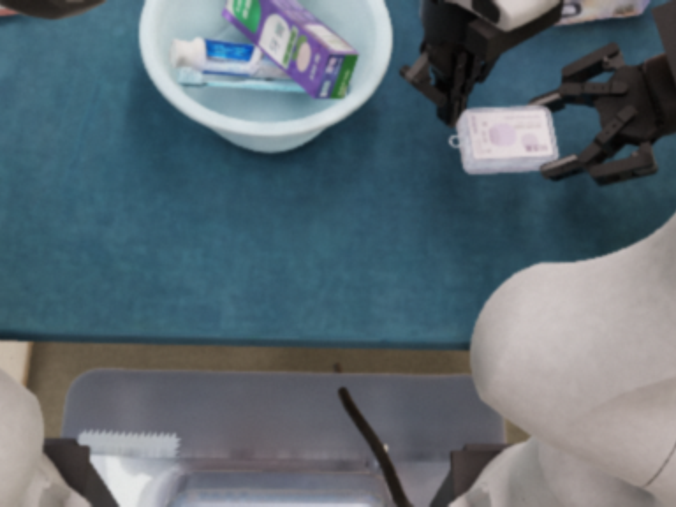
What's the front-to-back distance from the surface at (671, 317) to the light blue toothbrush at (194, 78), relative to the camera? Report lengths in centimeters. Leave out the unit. 52.1
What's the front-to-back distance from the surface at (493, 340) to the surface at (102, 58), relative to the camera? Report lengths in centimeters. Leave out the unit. 52.3
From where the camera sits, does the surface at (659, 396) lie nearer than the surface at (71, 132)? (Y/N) Y
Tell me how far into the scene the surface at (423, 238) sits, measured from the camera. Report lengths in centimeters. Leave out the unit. 102.8
